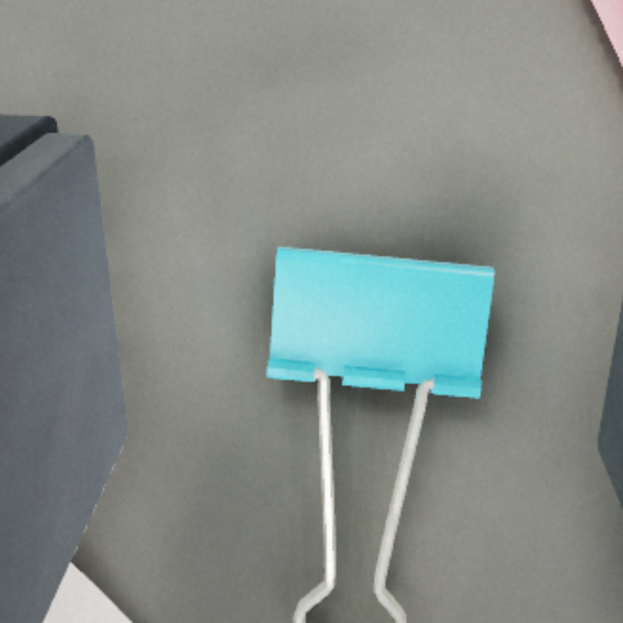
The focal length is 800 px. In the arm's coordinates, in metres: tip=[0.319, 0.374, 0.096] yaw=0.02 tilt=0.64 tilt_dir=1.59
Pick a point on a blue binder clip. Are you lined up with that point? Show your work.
Blue binder clip: pixel (390, 327)
Spot straight below the gripper: (362, 342)
Offset right in the picture ≈ 0.003 m
Offset up in the picture ≈ 0.002 m
Picture right, in the arm's axes = (cos(yaw), sin(yaw)) = (cos(0.02), sin(0.02)) = (1.000, 0.020)
Picture up, in the arm's axes = (-sin(yaw), cos(yaw)) = (-0.020, 1.000)
Move = offset right × picture right + offset up × picture up = 0.003 × (1.000, 0.020) + 0.002 × (-0.020, 1.000) = (0.003, 0.002) m
Target = tip + move = (0.319, 0.374) + (0.003, 0.002) = (0.322, 0.376) m
Length of the move = √(0.003² + 0.002²) = 0.004 m
Lined up (within 0.02 m)? 0.004 < 0.02, so yes
